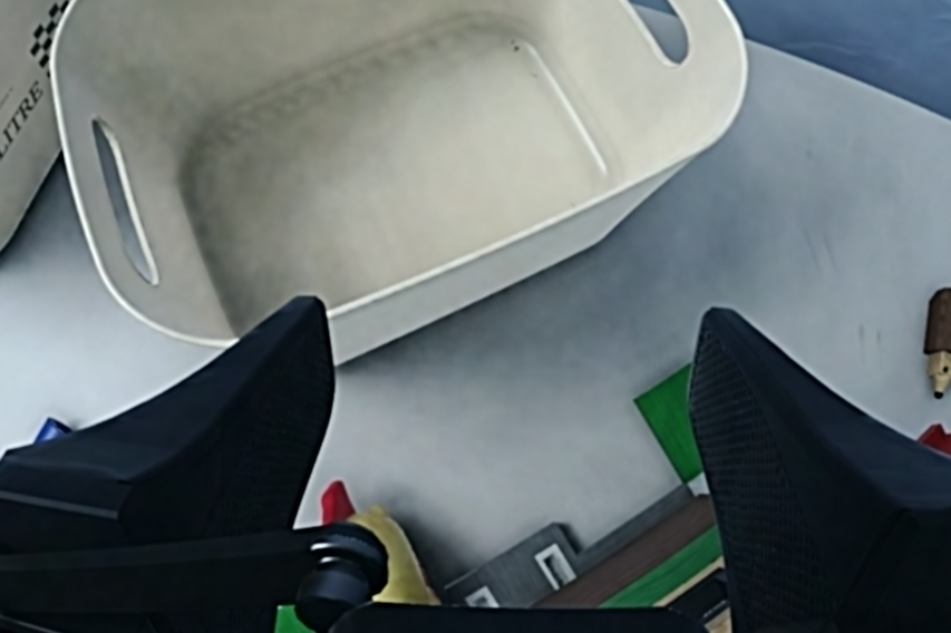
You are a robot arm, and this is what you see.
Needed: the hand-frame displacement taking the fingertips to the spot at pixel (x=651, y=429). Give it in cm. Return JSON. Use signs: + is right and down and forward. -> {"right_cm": 7.3, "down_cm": 16.3, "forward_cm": 16.6}
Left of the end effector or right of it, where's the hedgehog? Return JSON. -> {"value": "right"}
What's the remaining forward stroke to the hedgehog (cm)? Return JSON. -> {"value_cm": 21.5}
